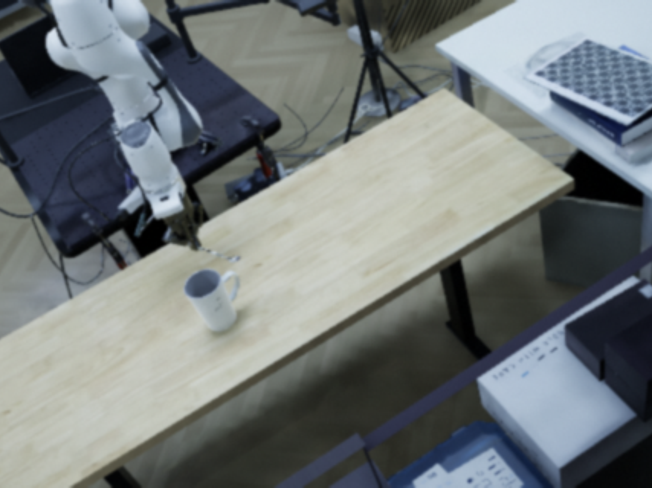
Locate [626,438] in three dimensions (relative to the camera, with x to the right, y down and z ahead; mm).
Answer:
(593, 384, 1580)

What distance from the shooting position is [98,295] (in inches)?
76.71

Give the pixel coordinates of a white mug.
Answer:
[199, 285]

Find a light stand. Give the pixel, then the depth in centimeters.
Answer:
(370,52), 285.9 centimeters

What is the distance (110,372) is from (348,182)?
0.74 meters

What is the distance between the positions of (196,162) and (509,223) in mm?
835

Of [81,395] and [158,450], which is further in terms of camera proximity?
[158,450]

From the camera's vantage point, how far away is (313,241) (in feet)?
6.20

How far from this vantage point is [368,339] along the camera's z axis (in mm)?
2507

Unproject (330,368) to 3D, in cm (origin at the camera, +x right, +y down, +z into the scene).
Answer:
(1.4, 38.6, 246.7)

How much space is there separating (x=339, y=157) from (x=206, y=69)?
60.5 cm

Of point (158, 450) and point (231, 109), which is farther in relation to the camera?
point (158, 450)

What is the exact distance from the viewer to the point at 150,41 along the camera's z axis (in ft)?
8.39

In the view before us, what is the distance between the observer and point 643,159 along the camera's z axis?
1.76 meters

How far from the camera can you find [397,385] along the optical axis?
7.765 feet

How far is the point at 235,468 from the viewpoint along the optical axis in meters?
2.31

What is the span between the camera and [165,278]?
193.0cm

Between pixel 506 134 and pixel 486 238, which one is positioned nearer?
pixel 486 238

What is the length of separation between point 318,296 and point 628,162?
74.0 centimetres
